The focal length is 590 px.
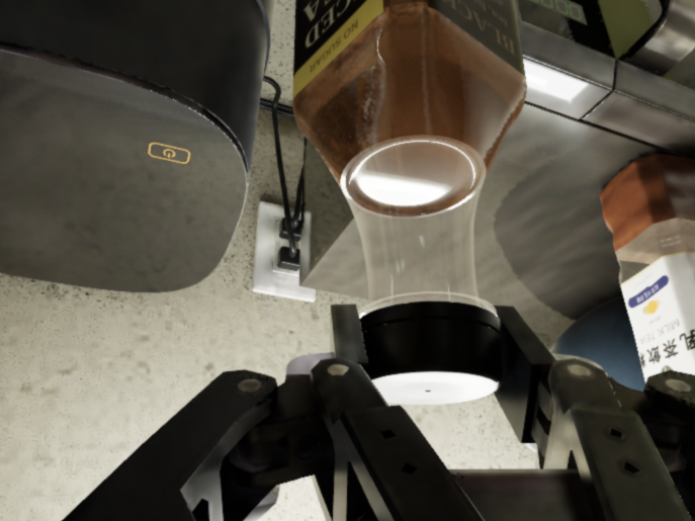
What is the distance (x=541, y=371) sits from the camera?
13.5cm

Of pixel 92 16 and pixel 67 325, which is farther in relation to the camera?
pixel 67 325

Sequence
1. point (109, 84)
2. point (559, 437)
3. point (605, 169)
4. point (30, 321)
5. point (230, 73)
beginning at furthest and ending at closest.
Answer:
point (30, 321) → point (605, 169) → point (230, 73) → point (109, 84) → point (559, 437)

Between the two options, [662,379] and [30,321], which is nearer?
[662,379]

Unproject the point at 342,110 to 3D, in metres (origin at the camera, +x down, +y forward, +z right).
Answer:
(-0.046, 0.181, -0.002)

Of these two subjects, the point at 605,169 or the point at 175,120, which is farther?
the point at 605,169

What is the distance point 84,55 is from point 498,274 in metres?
0.394

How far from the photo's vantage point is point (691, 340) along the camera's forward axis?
34.4 cm

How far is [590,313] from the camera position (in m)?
0.591

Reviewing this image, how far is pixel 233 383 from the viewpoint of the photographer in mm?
118

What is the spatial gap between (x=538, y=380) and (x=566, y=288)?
1.598 ft

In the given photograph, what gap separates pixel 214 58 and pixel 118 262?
0.205 meters

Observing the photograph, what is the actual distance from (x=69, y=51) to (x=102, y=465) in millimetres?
340

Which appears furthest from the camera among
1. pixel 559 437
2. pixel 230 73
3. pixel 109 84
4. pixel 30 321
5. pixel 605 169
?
pixel 30 321

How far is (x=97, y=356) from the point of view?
53.6 cm

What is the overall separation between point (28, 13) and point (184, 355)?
1.089 ft

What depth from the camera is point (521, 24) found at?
0.335 meters

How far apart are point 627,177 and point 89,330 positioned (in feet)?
1.542

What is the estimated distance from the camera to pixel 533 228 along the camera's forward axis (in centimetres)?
49.1

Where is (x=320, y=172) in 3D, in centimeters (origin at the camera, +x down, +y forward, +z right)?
(-8.8, 58.9, -2.7)

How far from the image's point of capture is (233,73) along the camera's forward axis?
39.4 cm

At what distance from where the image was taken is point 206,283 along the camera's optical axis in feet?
2.010

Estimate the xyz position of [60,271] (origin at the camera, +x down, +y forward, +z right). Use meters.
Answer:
(0.010, 0.505, -0.248)
